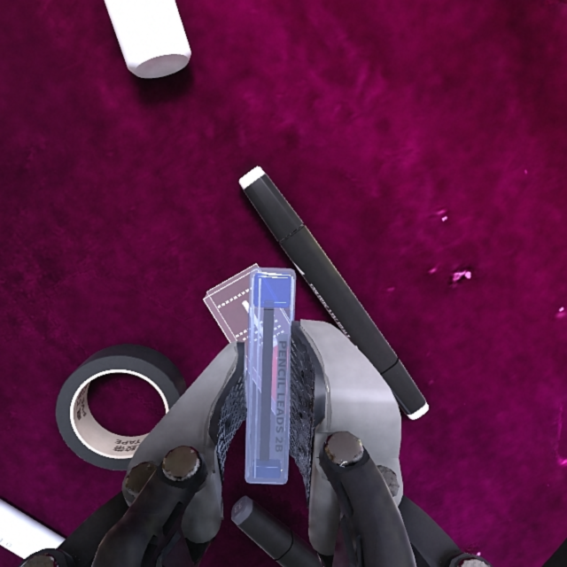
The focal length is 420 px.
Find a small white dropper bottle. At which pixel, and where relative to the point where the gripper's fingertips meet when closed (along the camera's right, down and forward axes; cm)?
(161, 28), offset (-4.2, -11.8, 1.8)

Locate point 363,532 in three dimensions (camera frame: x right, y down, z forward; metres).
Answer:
(0.014, 0.044, 0.074)

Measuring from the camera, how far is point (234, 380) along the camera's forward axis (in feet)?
0.384

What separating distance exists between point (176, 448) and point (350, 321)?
12.2 centimetres

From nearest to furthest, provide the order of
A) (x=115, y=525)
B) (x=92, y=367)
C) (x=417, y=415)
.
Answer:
(x=115, y=525), (x=92, y=367), (x=417, y=415)

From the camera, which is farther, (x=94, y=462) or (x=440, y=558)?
(x=94, y=462)

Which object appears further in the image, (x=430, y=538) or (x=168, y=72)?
(x=168, y=72)

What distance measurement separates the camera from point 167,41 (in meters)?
0.161

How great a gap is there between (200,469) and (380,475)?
37 mm

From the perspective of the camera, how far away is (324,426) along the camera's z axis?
0.311 ft

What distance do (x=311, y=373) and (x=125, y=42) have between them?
147 mm

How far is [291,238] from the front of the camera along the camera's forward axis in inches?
7.44

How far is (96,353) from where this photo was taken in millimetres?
200

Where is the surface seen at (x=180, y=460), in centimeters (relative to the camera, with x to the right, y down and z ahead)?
(-2.2, 3.8, 8.9)

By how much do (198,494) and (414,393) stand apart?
145mm

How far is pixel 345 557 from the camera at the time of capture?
0.257ft

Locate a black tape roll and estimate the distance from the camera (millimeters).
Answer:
(83, 436), 197 millimeters

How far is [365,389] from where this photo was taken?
9.4 cm

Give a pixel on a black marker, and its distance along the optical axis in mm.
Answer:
(335, 286), 195 mm

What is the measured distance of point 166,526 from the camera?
81mm
